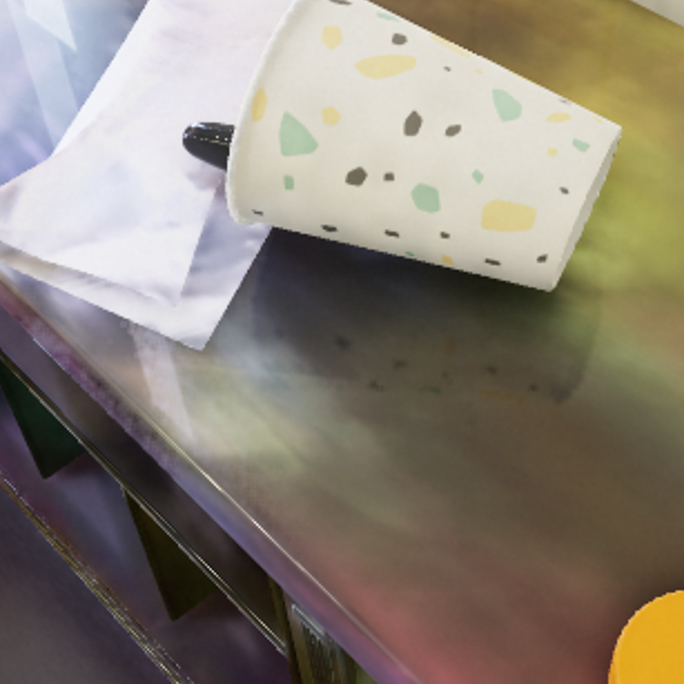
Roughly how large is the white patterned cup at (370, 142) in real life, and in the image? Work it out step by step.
True span ≈ 11.3 cm
Opposite edges: (249, 82), (575, 244)
Span in the image = √((575 - 249)² + (244 - 82)²) = 364 px
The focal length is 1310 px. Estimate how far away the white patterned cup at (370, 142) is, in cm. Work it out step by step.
Depth = focal length × true span / span in the image = 1310 × 11.3 / 364 = 40.7 cm
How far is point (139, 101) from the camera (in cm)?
52.6
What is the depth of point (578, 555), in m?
0.38
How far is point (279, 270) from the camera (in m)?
0.47
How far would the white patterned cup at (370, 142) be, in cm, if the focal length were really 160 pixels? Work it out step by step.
Depth = focal length × true span / span in the image = 160 × 11.3 / 364 = 5.0 cm
